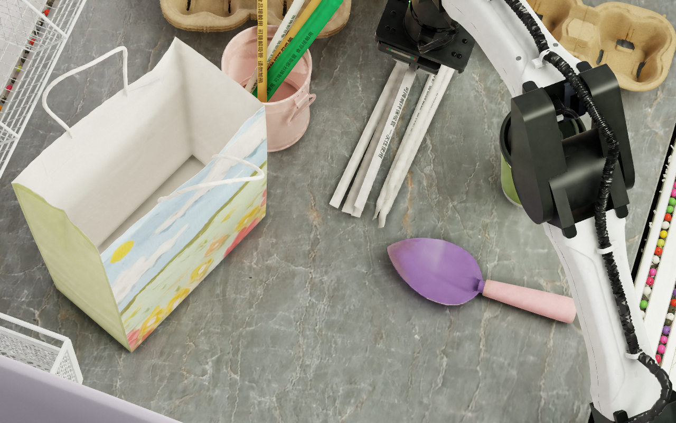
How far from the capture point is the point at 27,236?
1560 millimetres

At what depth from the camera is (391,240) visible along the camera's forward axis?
61.88 inches

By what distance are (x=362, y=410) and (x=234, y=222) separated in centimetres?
23.3

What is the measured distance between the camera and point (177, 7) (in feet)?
5.348

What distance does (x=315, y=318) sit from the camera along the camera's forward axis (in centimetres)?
153.5

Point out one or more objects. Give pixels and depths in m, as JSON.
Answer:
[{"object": "long white wire basket", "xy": [5, 141], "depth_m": 1.281}, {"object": "purple utensil", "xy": [425, 269], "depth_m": 1.548}, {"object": "paper bag", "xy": [182, 123], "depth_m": 1.512}]

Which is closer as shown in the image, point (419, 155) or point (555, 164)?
point (555, 164)

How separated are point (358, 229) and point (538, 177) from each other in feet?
1.184

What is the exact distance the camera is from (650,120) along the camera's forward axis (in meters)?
1.638

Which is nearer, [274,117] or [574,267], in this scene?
[574,267]

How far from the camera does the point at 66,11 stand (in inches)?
52.87

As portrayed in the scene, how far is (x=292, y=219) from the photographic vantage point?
157.7 centimetres

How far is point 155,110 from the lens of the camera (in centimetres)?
142.8

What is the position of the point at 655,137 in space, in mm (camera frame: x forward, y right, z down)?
(1630, 355, -83)

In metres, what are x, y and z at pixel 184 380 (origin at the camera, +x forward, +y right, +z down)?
(1.505, -0.159, 0.174)

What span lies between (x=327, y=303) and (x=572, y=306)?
256 mm

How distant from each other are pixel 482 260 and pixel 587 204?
28.7 cm

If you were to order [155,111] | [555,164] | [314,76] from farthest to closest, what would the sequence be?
1. [314,76]
2. [155,111]
3. [555,164]
